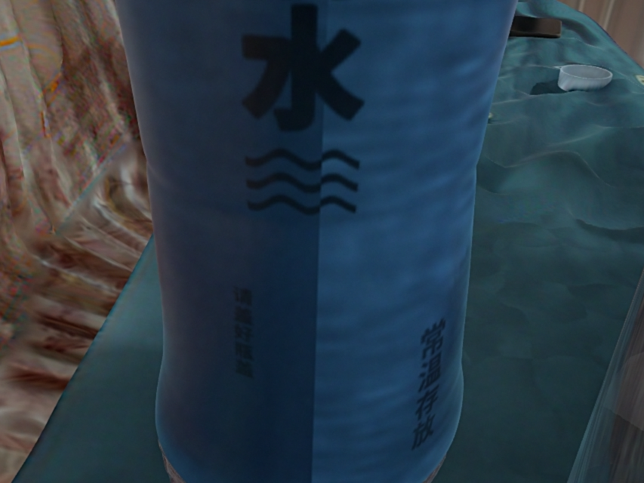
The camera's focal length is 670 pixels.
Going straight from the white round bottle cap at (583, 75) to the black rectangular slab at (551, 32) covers 13.3 cm.
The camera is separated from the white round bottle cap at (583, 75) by 56.0 cm.
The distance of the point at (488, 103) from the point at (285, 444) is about 8.5 cm.
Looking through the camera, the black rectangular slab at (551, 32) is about 67.2 cm away.
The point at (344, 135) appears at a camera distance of 11.3 cm.
